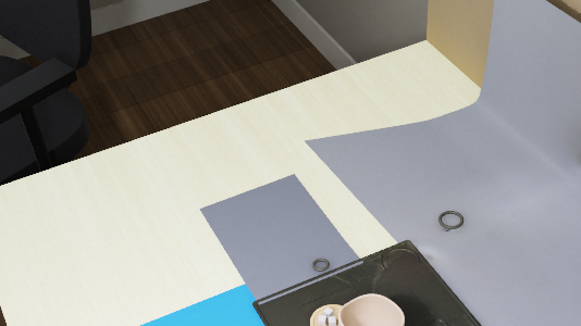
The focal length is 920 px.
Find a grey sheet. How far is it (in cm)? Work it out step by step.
Pixel: (262, 216)
Opposite edges: (227, 254), (325, 215)
Apparent size = √((325 − 227)² + (254 − 215)²) = 105 px
Real size ≈ 16.6 cm
Distance from the camera = focal length × real size / apparent size = 920 × 16.6 / 105 = 145.4 cm
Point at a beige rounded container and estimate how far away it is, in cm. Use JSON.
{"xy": [371, 321], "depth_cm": 122.1}
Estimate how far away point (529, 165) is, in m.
1.433
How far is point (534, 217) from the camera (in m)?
1.370
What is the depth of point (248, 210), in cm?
143.1
